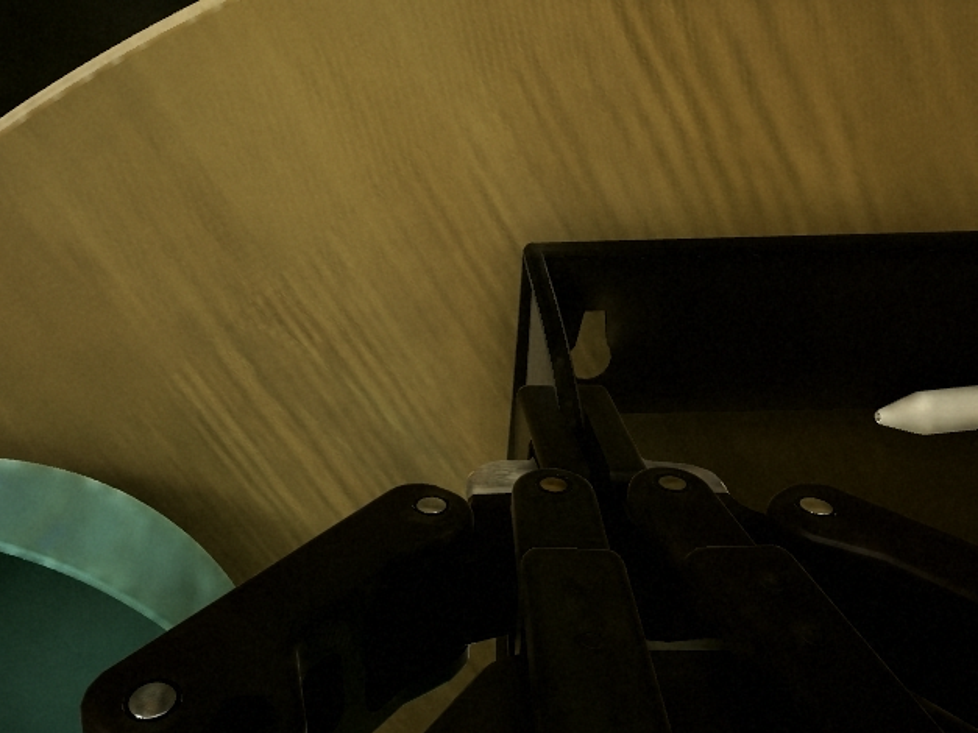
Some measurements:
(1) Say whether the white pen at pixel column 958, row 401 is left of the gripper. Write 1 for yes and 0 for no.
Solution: 0
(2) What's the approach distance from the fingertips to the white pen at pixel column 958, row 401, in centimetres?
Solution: 2.6
